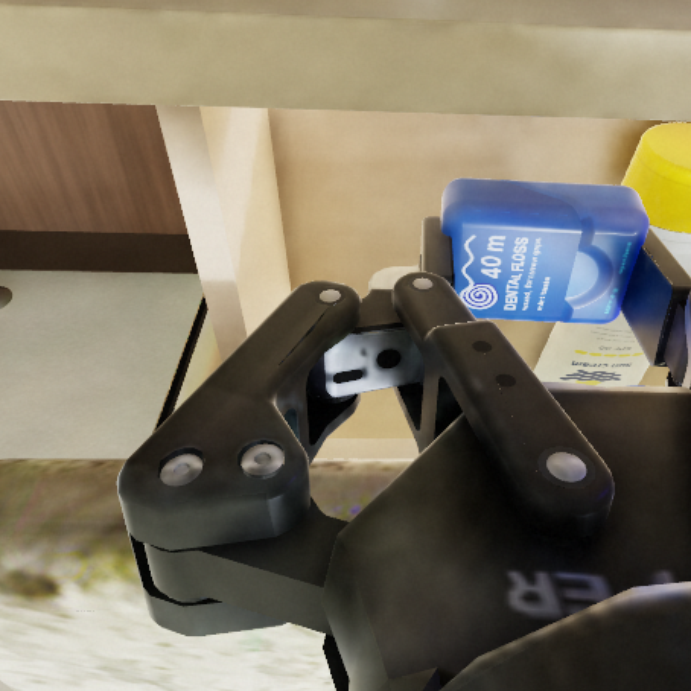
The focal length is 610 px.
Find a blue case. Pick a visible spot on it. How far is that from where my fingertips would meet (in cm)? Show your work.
Where the fingertips would meet: pixel (531, 247), depth ≈ 17.3 cm
Blue case: pixel (559, 251), depth ≈ 15.2 cm
Ahead = object depth - fingertip depth = 15.2 - 17.3 = -2.1 cm
Right of the fingertips ≈ 0.4 cm
Down from the fingertips ≈ 0.2 cm
Straight-line distance = sqrt(ahead^2 + right^2 + down^2) = sqrt((-2.1)^2 + 0.4^2 + 0.2^2) = 2.1 cm
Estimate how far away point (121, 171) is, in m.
1.022
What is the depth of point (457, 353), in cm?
9.5
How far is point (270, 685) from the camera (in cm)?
18.4
